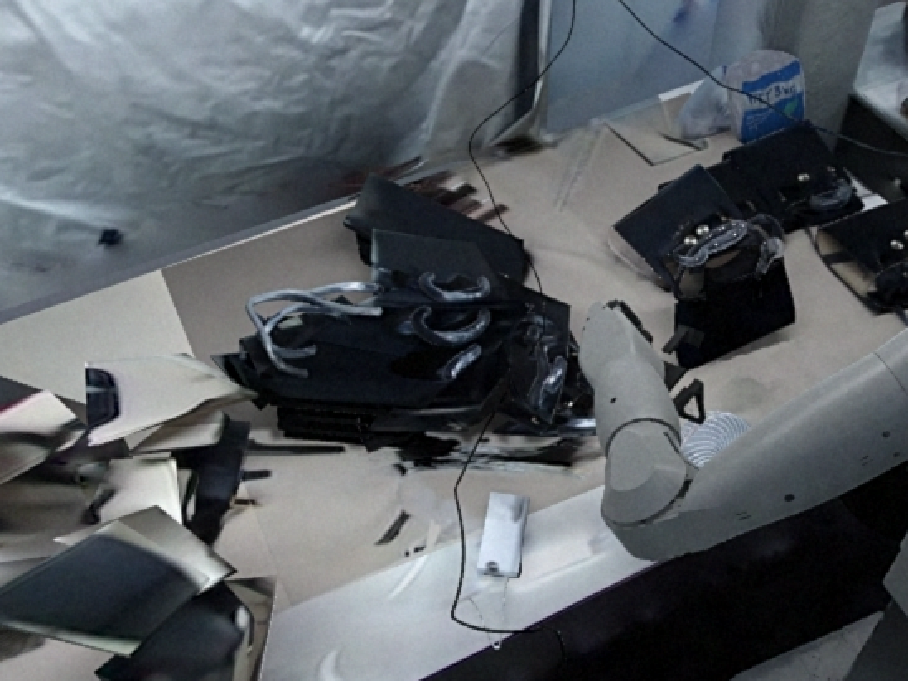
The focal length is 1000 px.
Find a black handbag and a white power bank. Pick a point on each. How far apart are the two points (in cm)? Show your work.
Black handbag: at (714, 297), depth ≈ 194.0 cm
White power bank: at (494, 564), depth ≈ 169.6 cm
Offset across the image ≈ 64.6 cm
Depth offset = 194.0 − 169.6 = 24.4 cm
Straight-line distance = √(offset across the image² + depth offset²) = √(64.6² + 24.4²) = 69.1 cm
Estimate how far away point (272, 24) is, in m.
2.013
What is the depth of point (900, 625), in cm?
171.8
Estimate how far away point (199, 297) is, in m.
2.135
